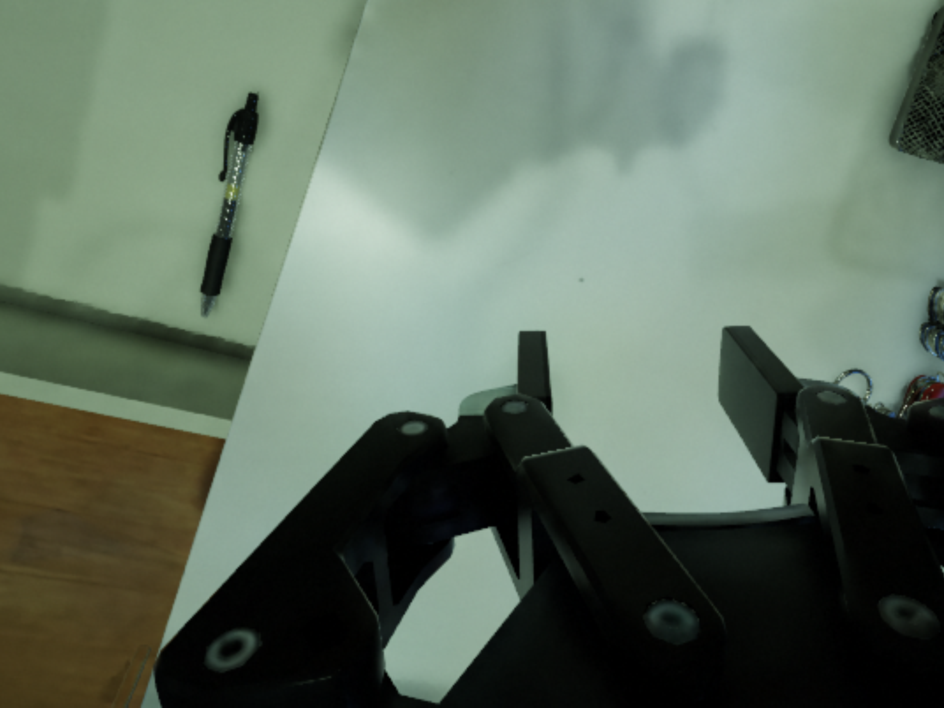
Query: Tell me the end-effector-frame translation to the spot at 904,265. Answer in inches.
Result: You'd move 6.9 inches to the right, 1.0 inches down and 6.6 inches forward.
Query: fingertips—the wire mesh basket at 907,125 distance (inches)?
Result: That's about 9.2 inches.
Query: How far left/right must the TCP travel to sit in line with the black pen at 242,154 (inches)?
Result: From here, 7.5 inches to the left.
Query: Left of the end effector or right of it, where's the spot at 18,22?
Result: Left, I think.
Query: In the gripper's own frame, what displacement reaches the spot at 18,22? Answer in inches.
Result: The hand-frame displacement from the fingertips to the spot at 18,22 is 11.6 inches to the left, 3.8 inches up and 8.9 inches forward.
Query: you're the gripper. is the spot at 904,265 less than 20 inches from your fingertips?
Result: Yes
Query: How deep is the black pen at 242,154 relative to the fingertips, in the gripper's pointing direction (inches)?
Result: About 9.2 inches.
